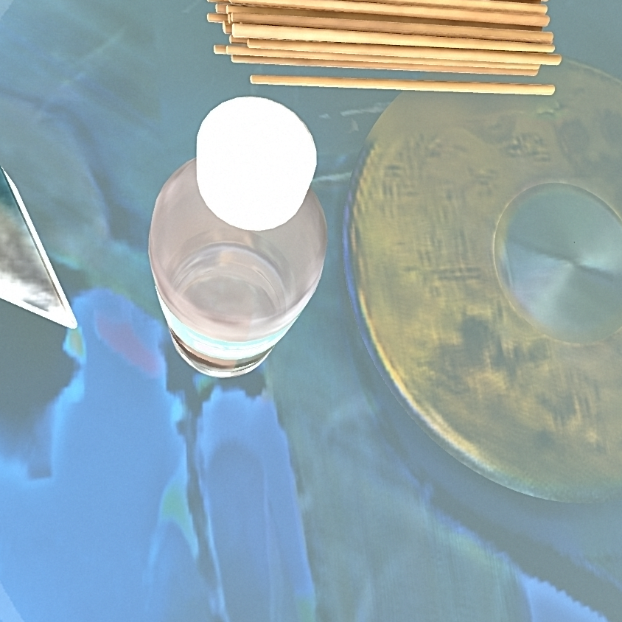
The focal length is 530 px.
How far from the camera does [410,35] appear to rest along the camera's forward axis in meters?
0.396

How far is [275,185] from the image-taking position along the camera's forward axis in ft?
0.440

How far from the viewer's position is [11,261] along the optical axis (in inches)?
12.15

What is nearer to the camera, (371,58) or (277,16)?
(277,16)

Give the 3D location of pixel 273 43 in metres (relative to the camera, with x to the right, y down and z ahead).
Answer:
(-0.025, -0.183, 0.379)

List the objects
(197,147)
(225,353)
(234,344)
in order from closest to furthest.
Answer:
(197,147), (234,344), (225,353)

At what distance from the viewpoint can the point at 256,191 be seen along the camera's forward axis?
13.3cm

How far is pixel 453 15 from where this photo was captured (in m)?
0.409

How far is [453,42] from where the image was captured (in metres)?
0.402

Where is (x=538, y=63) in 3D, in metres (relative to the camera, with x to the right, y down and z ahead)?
(0.182, -0.196, 0.430)

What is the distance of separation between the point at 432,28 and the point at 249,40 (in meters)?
0.135

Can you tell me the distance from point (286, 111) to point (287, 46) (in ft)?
0.907

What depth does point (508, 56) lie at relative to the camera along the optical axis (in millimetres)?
419

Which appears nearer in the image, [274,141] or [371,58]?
[274,141]

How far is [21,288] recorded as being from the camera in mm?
306

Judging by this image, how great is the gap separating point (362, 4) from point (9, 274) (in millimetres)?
298

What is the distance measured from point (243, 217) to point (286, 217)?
0.012m

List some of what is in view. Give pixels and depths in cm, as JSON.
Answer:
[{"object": "chopstick", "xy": [415, 12], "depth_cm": 40.2}]
